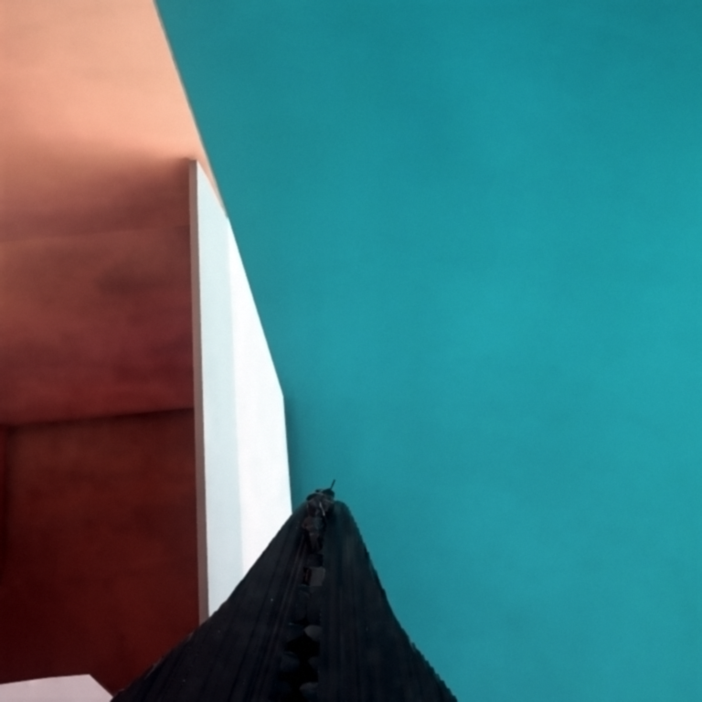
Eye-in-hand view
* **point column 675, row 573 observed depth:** 38 centimeters
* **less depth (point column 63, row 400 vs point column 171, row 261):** Point column 171, row 261
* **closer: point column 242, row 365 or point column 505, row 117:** Point column 242, row 365
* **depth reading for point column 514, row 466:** 40 centimeters
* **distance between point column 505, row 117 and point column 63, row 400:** 34 centimeters
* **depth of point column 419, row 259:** 43 centimeters
